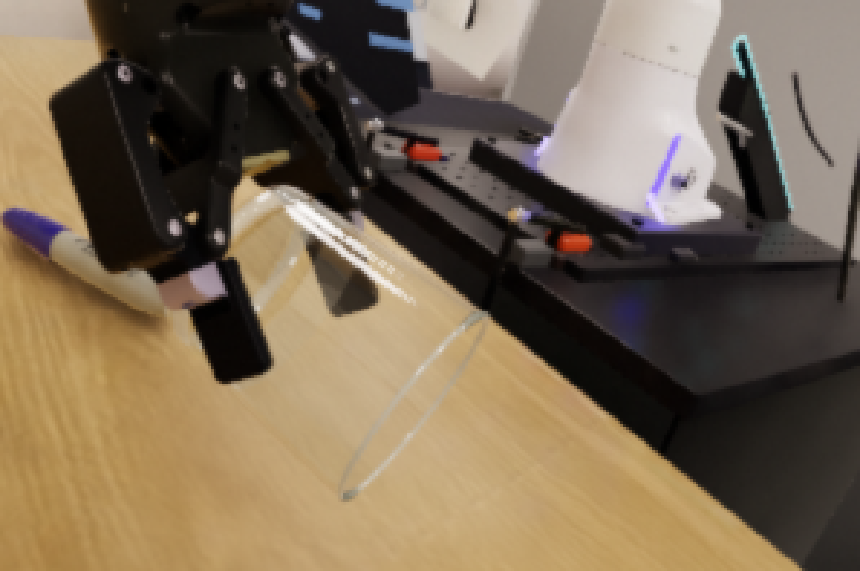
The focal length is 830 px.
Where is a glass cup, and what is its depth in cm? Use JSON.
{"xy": [376, 321], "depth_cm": 25.3}
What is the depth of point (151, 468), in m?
0.305
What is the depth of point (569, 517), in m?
0.360
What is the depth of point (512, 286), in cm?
66.9
